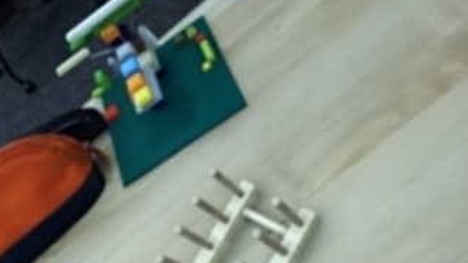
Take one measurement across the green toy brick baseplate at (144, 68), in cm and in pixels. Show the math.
True span ≈ 15.7 cm
Endpoints: (107, 3), (189, 145)
Apparent span = √((189 - 107)² + (145 - 3)²) = 164 px
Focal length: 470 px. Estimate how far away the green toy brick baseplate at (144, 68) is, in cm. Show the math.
Distance from the camera = focal length × true span / apparent span = 470 × 15.7 / 164 = 45.0 cm
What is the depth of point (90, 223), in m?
0.501
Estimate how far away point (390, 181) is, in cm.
37.6
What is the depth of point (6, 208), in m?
0.463
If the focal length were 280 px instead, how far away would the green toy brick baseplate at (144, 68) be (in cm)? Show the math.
Distance from the camera = focal length × true span / apparent span = 280 × 15.7 / 164 = 26.8 cm
